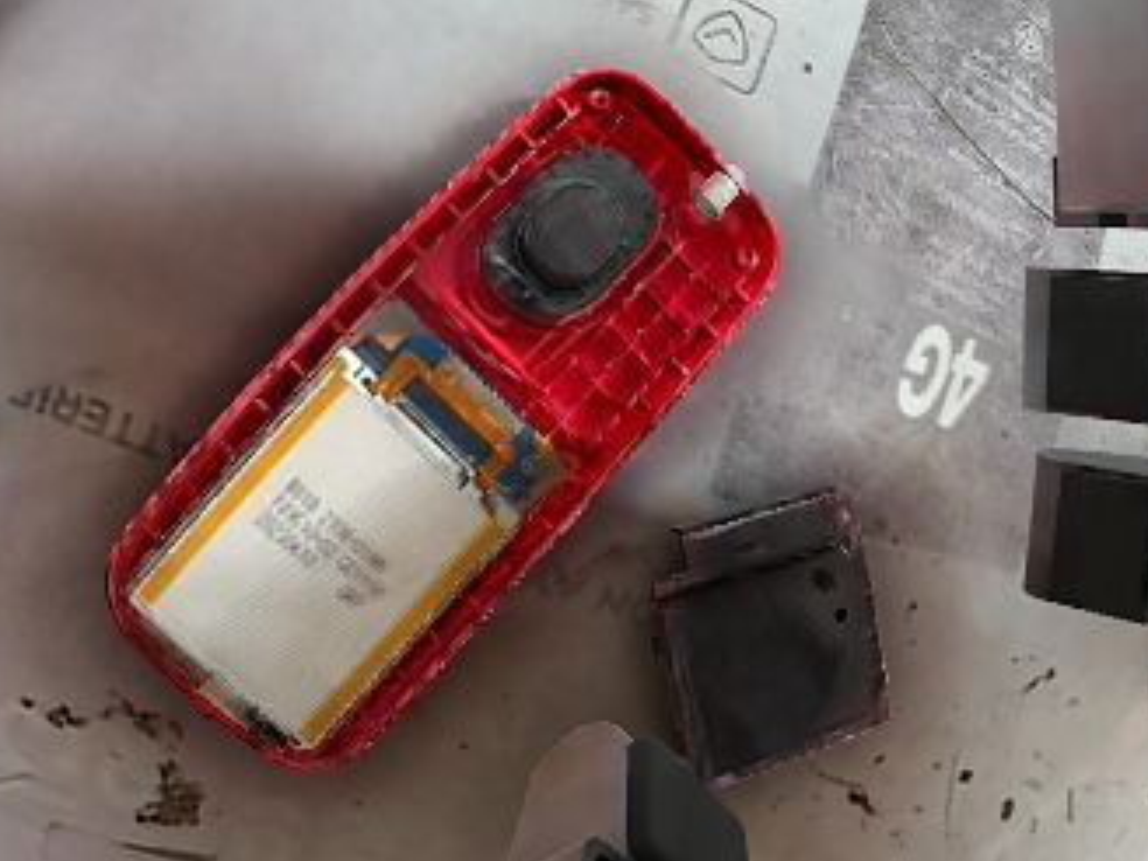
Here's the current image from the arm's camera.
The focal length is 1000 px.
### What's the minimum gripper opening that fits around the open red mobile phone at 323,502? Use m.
0.047 m

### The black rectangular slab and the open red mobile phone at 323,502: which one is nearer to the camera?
the open red mobile phone

